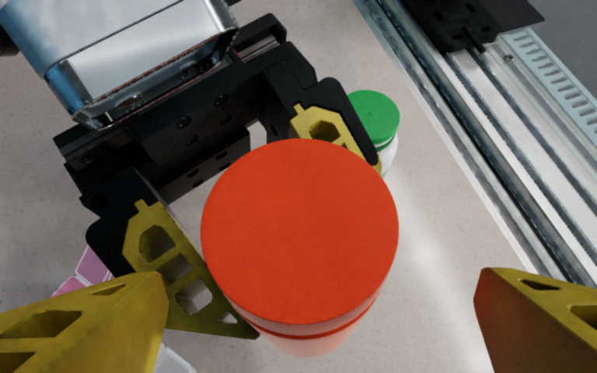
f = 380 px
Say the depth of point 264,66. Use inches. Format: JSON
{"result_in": 5.6}
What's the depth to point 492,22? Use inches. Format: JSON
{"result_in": 16.3}
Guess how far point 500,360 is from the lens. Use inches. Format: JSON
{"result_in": 3.3}
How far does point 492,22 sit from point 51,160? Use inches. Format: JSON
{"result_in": 18.4}
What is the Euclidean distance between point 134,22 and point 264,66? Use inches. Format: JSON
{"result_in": 2.8}
